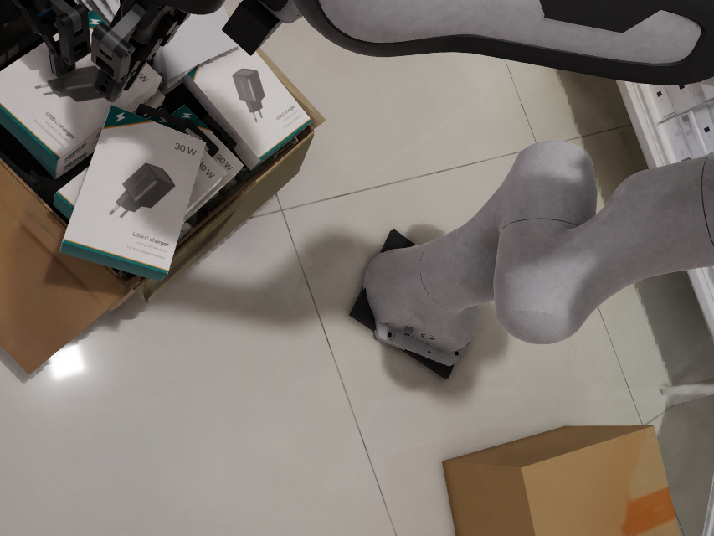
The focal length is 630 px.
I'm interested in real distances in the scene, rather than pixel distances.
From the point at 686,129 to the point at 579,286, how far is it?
26.55 inches

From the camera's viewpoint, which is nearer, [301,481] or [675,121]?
[301,481]

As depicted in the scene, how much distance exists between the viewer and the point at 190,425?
852 mm

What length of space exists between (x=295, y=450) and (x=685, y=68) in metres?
0.728

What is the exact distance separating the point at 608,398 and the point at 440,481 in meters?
0.426

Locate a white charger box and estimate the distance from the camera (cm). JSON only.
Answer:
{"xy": [116, 185], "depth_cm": 61.1}

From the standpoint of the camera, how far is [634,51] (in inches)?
13.44

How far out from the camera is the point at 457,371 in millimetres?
1076

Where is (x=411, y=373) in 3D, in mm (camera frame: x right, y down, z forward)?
(89, 173, 1032)

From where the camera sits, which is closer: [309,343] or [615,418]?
[309,343]

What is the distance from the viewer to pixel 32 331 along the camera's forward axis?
0.707 metres

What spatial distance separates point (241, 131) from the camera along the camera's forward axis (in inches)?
30.30

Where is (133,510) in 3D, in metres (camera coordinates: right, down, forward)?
(-0.281, 0.305, 0.797)

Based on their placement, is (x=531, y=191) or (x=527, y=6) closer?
(x=527, y=6)

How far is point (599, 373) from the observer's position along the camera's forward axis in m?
1.234

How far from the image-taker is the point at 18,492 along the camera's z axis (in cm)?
74.4

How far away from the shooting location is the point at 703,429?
4.407 feet

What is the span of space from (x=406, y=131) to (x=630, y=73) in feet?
2.620
